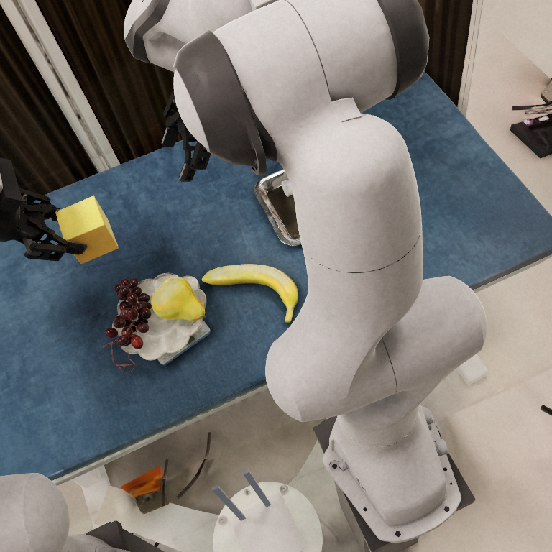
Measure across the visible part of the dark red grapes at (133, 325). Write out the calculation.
Real span ≈ 5.9 cm
Opposite edges: (113, 321), (148, 328)
Span in the image = √((148 − 113)² + (328 − 321)²) = 36 px
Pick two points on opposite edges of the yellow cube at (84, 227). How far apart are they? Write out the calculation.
Real span ≈ 9.8 cm
Opposite edges: (74, 203), (97, 257)
Span in the image = √((97 − 74)² + (257 − 203)²) = 59 px
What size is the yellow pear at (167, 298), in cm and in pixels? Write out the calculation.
Real span ≈ 7.7 cm
Opposite edges: (151, 298), (197, 298)
Span in the image = 197 − 151 = 46 px
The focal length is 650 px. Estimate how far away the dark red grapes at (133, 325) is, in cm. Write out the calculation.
Depth = focal length × real span ÷ span in the image = 650 × 5.9 ÷ 36 = 106.5 cm
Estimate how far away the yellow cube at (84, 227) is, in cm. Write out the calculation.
Depth = focal length × real span ÷ span in the image = 650 × 9.8 ÷ 59 = 108.0 cm
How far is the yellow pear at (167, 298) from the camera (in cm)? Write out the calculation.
Depth = focal length × real span ÷ span in the image = 650 × 7.7 ÷ 46 = 108.8 cm
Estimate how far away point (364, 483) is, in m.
0.909
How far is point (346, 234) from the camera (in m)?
0.519
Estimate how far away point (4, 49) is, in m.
1.200
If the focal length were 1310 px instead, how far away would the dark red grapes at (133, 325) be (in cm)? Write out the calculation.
Depth = focal length × real span ÷ span in the image = 1310 × 5.9 ÷ 36 = 214.7 cm
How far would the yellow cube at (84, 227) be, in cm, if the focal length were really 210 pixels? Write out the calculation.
Depth = focal length × real span ÷ span in the image = 210 × 9.8 ÷ 59 = 34.9 cm
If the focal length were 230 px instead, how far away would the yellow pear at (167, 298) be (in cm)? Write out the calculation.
Depth = focal length × real span ÷ span in the image = 230 × 7.7 ÷ 46 = 38.5 cm
